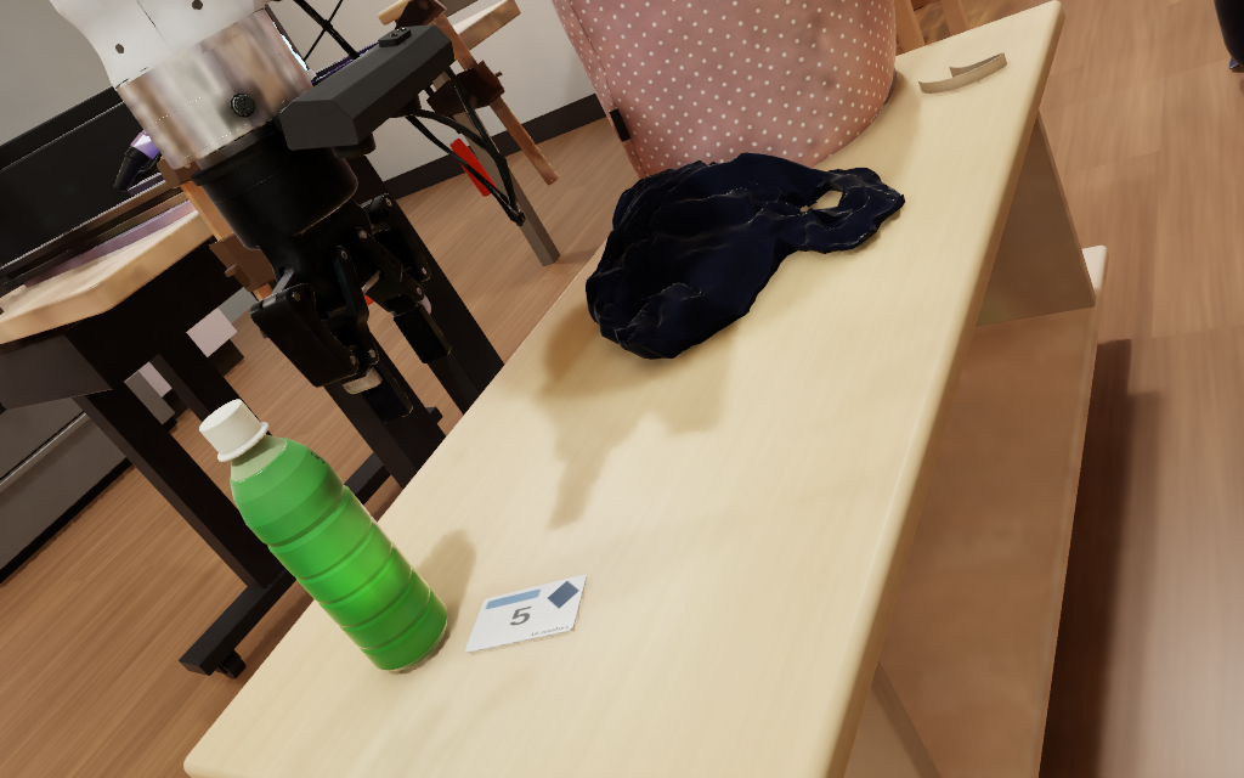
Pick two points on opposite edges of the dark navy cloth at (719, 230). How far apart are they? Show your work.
Actual span ≈ 27.5 cm
Edges: (589, 312), (818, 169)
Apparent span = √((818 - 589)² + (312 - 169)²) = 270 px
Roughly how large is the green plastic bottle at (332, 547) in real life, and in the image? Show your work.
Actual span ≈ 18.4 cm
Edges: (249, 448), (424, 658)
Apparent span = √((424 - 249)² + (658 - 448)²) = 273 px
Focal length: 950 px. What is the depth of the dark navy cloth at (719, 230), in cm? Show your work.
Depth = focal length × actual span / apparent span = 950 × 27.5 / 270 = 96.8 cm
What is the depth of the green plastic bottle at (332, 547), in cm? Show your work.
Depth = focal length × actual span / apparent span = 950 × 18.4 / 273 = 64.0 cm
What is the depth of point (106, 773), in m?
1.635
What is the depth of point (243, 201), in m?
0.504
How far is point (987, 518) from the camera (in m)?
0.950
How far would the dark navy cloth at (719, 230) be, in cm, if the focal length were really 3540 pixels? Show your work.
Depth = focal length × actual span / apparent span = 3540 × 27.5 / 270 = 360.6 cm
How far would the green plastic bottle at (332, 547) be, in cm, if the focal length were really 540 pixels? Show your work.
Depth = focal length × actual span / apparent span = 540 × 18.4 / 273 = 36.4 cm
